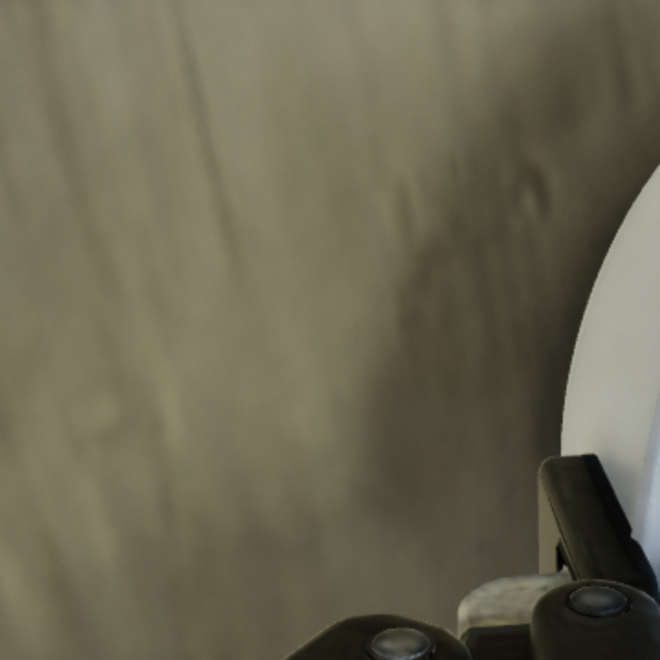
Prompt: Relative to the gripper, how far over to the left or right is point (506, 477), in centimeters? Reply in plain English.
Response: Lining my fingers up with point (506, 477) takes a sideways move of 1.4 cm left.

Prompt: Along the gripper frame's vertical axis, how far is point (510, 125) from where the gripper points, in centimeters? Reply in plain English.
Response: The up/down move of the end effector in its own frame that lines it up with point (510, 125) is 4.6 cm up.

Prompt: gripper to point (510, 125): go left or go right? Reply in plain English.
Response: Aligning the TCP with point (510, 125) requires a shift to the left.

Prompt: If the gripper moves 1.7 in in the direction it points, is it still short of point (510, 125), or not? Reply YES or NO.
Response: NO

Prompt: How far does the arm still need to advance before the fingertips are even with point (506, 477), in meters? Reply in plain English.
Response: In the pointing direction, the distance still to close between the jaws and point (506, 477) is 0.024 m.

